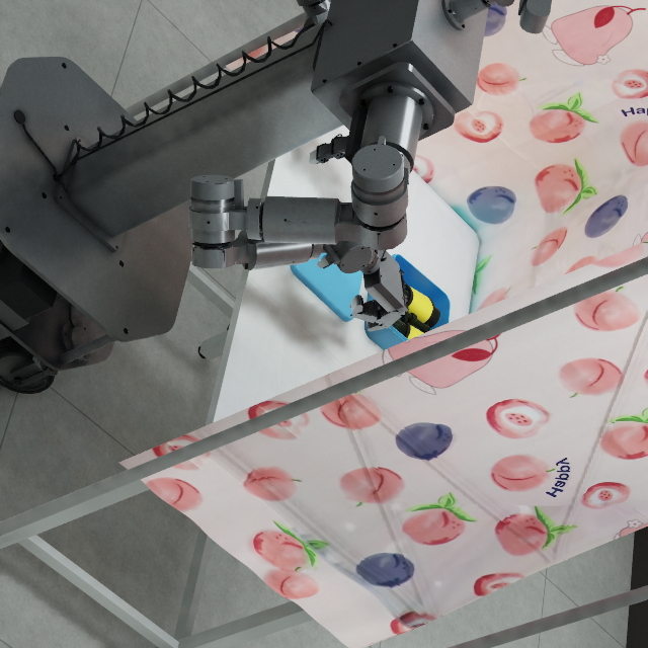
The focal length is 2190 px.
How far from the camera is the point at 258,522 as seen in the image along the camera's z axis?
12.819 ft

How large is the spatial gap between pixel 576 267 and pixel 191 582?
1.021m

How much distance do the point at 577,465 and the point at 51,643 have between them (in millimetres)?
1258

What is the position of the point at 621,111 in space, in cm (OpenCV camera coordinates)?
(60.0, -42.8, 442.4)

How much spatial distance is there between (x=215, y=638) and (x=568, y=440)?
1030mm

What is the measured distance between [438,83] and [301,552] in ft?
2.894

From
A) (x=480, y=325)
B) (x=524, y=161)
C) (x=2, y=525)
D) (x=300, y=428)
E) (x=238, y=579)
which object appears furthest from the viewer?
(x=238, y=579)

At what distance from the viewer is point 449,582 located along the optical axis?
3.983 metres

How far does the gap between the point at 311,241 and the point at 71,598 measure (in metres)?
1.180

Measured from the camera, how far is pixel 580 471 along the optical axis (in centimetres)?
370.6

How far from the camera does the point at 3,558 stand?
14.303ft

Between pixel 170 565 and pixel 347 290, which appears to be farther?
pixel 170 565

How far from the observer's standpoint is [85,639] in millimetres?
4463

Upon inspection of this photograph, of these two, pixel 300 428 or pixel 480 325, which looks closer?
pixel 480 325

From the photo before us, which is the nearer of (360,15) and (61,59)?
(360,15)

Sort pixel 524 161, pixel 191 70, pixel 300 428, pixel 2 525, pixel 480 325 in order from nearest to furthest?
1. pixel 480 325
2. pixel 300 428
3. pixel 2 525
4. pixel 524 161
5. pixel 191 70

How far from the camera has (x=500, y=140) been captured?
4.523 m

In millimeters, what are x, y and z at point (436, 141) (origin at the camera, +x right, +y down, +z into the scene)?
(234, -380, 4554)

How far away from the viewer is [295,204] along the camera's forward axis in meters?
3.647

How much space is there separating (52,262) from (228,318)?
1.104 m

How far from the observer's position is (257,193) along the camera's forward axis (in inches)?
215.39

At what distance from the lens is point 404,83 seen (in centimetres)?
368.7

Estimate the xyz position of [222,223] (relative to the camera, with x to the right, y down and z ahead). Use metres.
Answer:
(-0.170, -0.168, 3.660)
